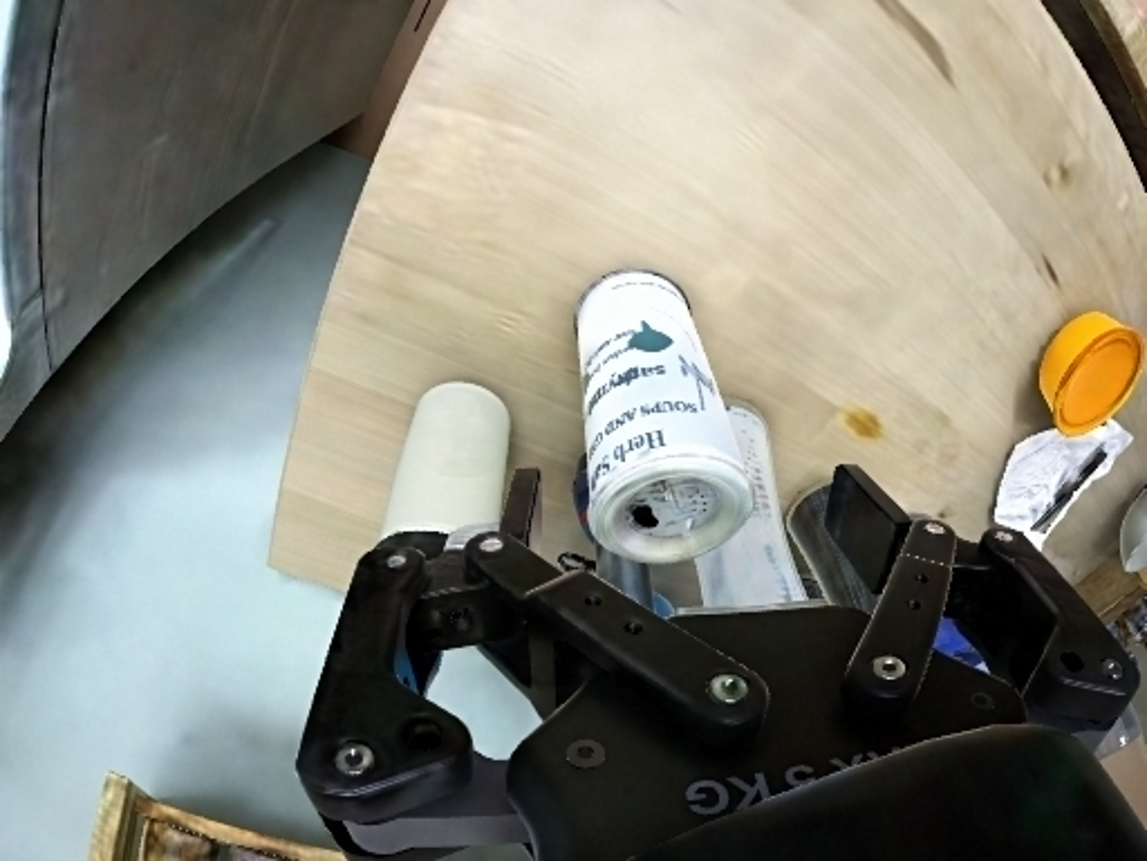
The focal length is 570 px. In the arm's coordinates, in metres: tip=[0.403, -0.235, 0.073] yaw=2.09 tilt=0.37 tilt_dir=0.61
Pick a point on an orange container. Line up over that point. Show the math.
Orange container: pixel (1054, 359)
Going straight down, the gripper lands at: (643, 315)
Error right in the image ≈ 0.247 m
Error up in the image ≈ -0.007 m
Image right, in the arm's axes = (cos(yaw), sin(yaw)) = (cos(2.09), sin(2.09)) = (-0.496, 0.868)
Image up, in the arm's axes = (-sin(yaw), cos(yaw)) = (-0.868, -0.496)
Move = error right × image right + error up × image up = 0.247 × (-0.496, 0.868) + (-0.007) × (-0.868, -0.496) = (-0.116, 0.218) m
Target = tip + move = (0.403, -0.235) + (-0.116, 0.218) = (0.287, -0.017) m
Length of the move = √((-0.116)² + 0.218²) = 0.247 m
Lined up before moving (within 0.02 m)? 0.247 ≥ 0.02, so no
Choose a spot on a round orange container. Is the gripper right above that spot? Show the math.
Round orange container: pixel (1105, 380)
Going straight down, the gripper lands at: (643, 315)
Error right in the image ≈ 0.285 m
Error up in the image ≈ -0.007 m
Image right, in the arm's axes = (cos(yaw), sin(yaw)) = (cos(2.09), sin(2.09)) = (-0.496, 0.868)
Image up, in the arm's axes = (-sin(yaw), cos(yaw)) = (-0.868, -0.496)
Move = error right × image right + error up × image up = 0.285 × (-0.496, 0.868) + (-0.007) × (-0.868, -0.496) = (-0.135, 0.251) m
Target = tip + move = (0.403, -0.235) + (-0.135, 0.251) = (0.268, 0.016) m
Length of the move = √((-0.135)² + 0.251²) = 0.285 m
Lined up (within 0.02 m)? 0.285 ≥ 0.02, so no
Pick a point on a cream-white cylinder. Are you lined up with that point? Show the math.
Cream-white cylinder: pixel (473, 449)
Going straight down, the gripper lands at: (643, 315)
Error right in the image ≈ -0.073 m
Error up in the image ≈ -0.037 m
Image right, in the arm's axes = (cos(yaw), sin(yaw)) = (cos(2.09), sin(2.09)) = (-0.496, 0.868)
Image up, in the arm's axes = (-sin(yaw), cos(yaw)) = (-0.868, -0.496)
Move = error right × image right + error up × image up = -0.073 × (-0.496, 0.868) + (-0.037) × (-0.868, -0.496) = (0.068, -0.045) m
Target = tip + move = (0.403, -0.235) + (0.068, -0.045) = (0.471, -0.280) m
Length of the move = √(0.068² + (-0.045)²) = 0.082 m
Lined up (within 0.02 m)? 0.082 ≥ 0.02, so no
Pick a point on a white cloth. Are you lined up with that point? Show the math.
White cloth: pixel (1049, 460)
Going straight down, the gripper lands at: (643, 315)
Error right in the image ≈ 0.328 m
Error up in the image ≈ -0.107 m
Image right, in the arm's axes = (cos(yaw), sin(yaw)) = (cos(2.09), sin(2.09)) = (-0.496, 0.868)
Image up, in the arm's axes = (-sin(yaw), cos(yaw)) = (-0.868, -0.496)
Move = error right × image right + error up × image up = 0.328 × (-0.496, 0.868) + (-0.107) × (-0.868, -0.496) = (-0.070, 0.338) m
Target = tip + move = (0.403, -0.235) + (-0.070, 0.338) = (0.333, 0.103) m
Length of the move = √((-0.070)² + 0.338²) = 0.345 m
Lined up (within 0.02 m)? 0.345 ≥ 0.02, so no
